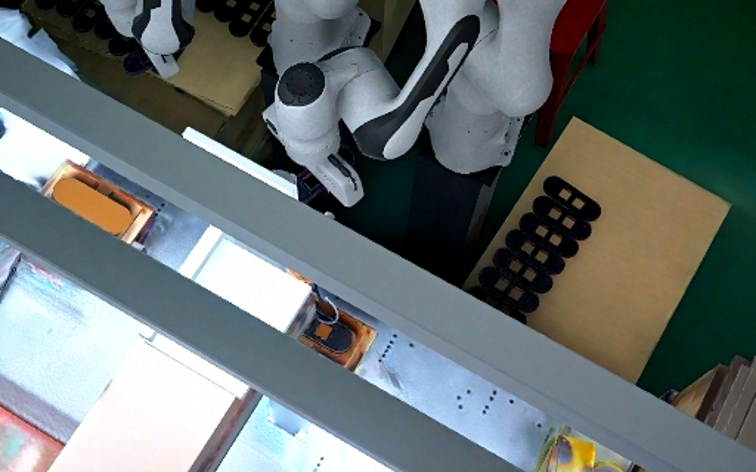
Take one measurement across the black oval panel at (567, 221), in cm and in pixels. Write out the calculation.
Physical size ≈ 14.1 cm
Edges: (534, 200), (590, 235)
Size in pixels = √((590 − 534)² + (235 − 200)²) = 66 px
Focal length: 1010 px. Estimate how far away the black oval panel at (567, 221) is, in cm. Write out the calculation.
Distance from the camera = focal length × physical size / size in pixels = 1010 × 14.1 / 66 = 215.8 cm
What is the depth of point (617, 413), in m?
0.74
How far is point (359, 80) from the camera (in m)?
1.47
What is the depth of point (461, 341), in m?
0.76
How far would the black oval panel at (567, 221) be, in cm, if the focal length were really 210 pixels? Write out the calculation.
Distance from the camera = focal length × physical size / size in pixels = 210 × 14.1 / 66 = 44.9 cm
